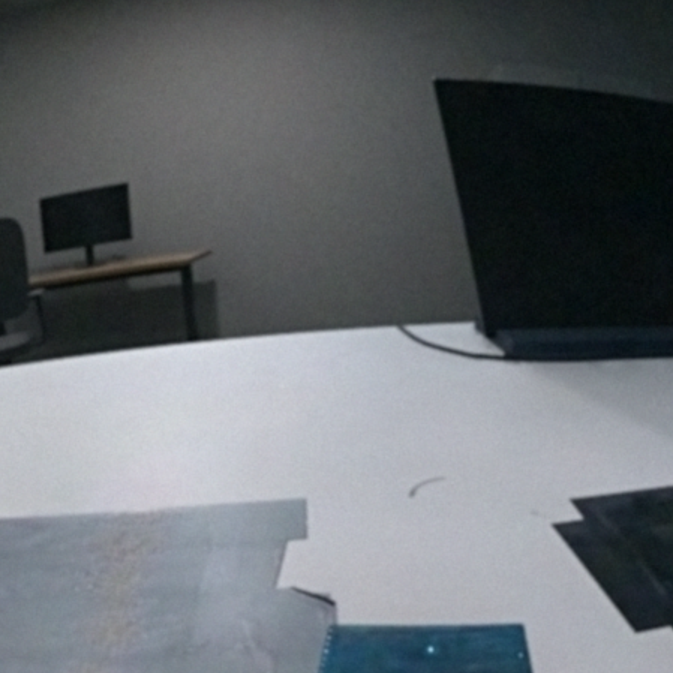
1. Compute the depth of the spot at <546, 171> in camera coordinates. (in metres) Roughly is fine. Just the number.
0.66
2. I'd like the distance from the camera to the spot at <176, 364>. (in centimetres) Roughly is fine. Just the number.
73
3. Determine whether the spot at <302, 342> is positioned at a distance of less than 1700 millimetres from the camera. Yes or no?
yes
